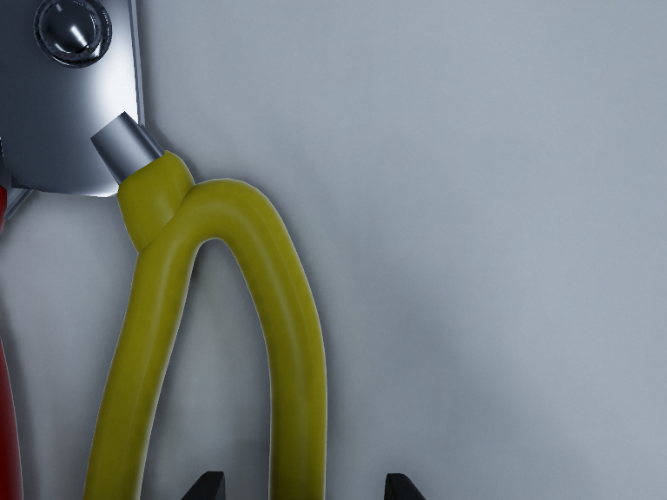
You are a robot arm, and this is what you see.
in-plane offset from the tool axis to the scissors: 3.8 cm left, 5.9 cm up
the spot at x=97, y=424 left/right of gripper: left
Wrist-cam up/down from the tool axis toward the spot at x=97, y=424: up
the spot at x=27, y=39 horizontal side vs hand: left
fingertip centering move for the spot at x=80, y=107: 3.3 cm left, 5.9 cm up
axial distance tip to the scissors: 2.0 cm
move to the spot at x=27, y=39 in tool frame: 4.1 cm left, 6.9 cm up, 2.3 cm forward
